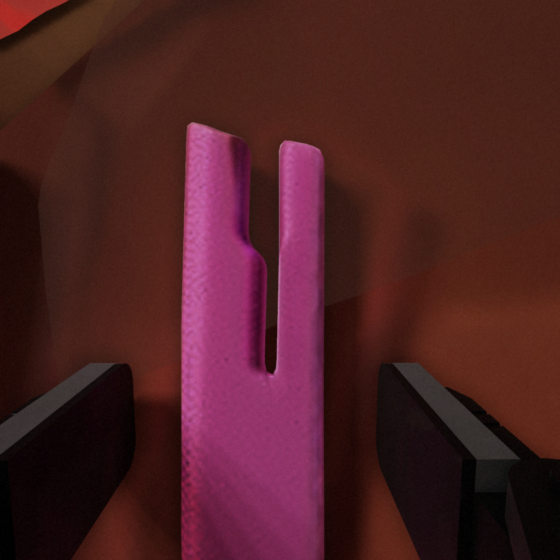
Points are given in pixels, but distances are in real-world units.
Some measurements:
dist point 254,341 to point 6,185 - 70 mm
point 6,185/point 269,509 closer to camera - point 269,509
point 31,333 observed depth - 90 mm
